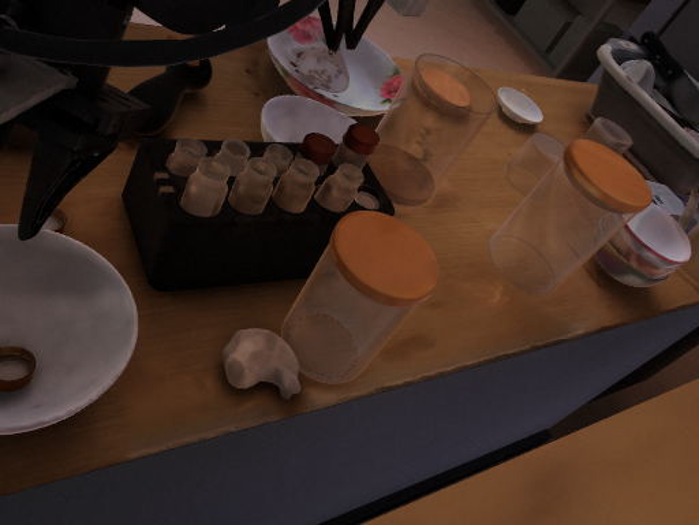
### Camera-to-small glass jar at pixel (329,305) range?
17.4 inches

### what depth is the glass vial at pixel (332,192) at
19.7 inches

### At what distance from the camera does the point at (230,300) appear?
20.4 inches

